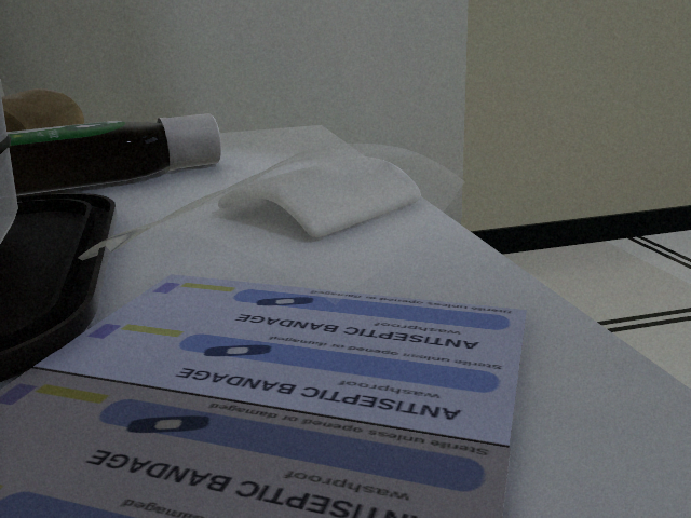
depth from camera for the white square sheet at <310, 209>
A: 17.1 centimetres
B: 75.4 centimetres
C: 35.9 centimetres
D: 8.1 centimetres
A: 17.1 centimetres
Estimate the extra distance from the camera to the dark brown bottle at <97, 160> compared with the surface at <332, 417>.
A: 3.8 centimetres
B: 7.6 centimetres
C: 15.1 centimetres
C: 15.1 centimetres
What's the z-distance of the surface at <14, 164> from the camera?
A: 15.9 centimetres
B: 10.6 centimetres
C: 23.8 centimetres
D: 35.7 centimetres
C: 23.8 centimetres
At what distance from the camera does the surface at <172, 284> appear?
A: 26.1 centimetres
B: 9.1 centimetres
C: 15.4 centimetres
C: 15.4 centimetres
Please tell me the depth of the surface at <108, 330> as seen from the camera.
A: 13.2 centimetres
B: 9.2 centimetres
A: 13.2 centimetres
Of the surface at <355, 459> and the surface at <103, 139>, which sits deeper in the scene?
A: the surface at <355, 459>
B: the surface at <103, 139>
B: the surface at <103, 139>
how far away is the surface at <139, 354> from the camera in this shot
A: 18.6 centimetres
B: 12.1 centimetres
B: 12.1 centimetres
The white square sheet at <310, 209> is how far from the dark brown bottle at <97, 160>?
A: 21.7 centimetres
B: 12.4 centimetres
B: 12.4 centimetres
